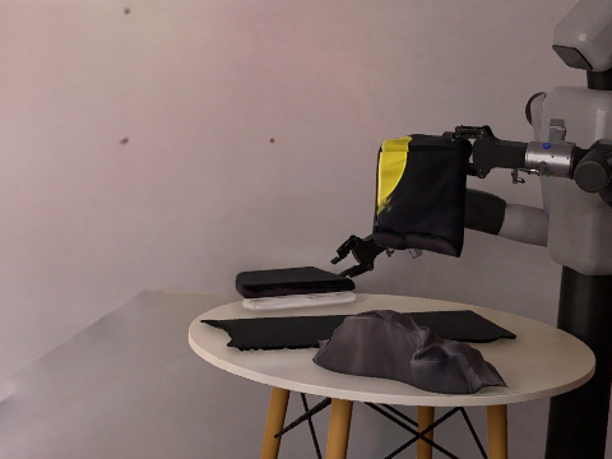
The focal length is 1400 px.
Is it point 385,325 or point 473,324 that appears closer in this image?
point 385,325

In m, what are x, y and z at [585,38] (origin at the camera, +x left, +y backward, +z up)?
(-0.565, -2.824, 0.385)

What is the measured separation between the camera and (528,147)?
2.370m

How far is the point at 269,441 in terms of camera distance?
2.938 metres

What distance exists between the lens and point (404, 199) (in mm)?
2414

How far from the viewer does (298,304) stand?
3.002 m

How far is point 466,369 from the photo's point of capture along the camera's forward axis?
8.004 feet

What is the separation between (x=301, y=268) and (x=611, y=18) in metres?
0.890

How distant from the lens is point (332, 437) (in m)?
2.607

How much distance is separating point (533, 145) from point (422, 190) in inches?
8.00

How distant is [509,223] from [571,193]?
320mm

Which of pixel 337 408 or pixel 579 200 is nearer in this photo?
pixel 337 408

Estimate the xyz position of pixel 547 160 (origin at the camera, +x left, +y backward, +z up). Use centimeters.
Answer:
(-40.6, -235.2, 11.7)

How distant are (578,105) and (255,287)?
2.532 ft

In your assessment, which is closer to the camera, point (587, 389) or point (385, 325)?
point (385, 325)

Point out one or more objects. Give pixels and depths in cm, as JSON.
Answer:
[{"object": "folded black shirt", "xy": [247, 287], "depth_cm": 295.0}]

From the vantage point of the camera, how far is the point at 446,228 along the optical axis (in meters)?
2.387

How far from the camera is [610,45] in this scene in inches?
111.64
